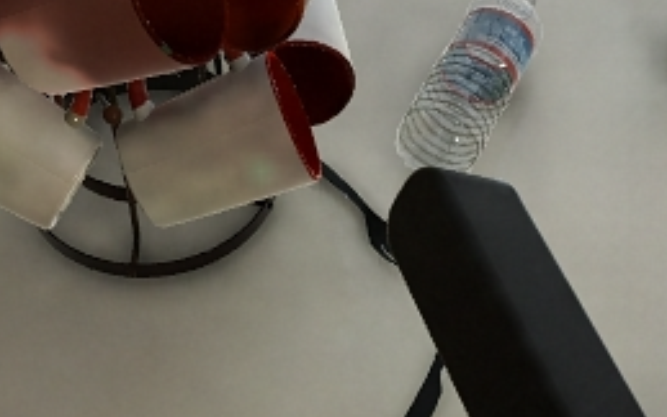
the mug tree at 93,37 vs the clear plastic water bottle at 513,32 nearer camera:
the mug tree
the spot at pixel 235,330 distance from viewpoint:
104.1 cm
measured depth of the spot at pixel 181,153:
93.5 cm
